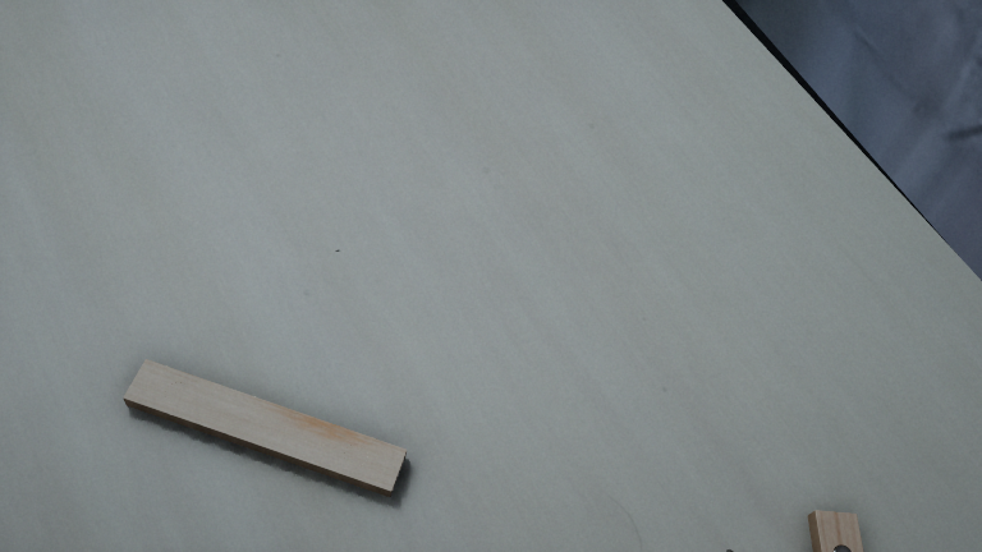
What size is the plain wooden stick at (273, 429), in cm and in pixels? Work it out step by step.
Physical size ~ 10.6 cm
Edges: (133, 381), (398, 473)
Size in pixels = sqrt((398 - 133)**2 + (473 - 381)**2) = 281 px
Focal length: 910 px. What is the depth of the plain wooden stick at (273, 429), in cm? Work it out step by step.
Depth = focal length * physical size / size in pixels = 910 * 10.6 / 281 = 34.3 cm
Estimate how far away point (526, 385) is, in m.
0.376
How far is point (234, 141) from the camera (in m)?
0.417
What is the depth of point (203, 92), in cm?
42.9
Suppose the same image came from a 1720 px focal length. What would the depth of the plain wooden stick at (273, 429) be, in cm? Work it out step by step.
Depth = focal length * physical size / size in pixels = 1720 * 10.6 / 281 = 64.9 cm
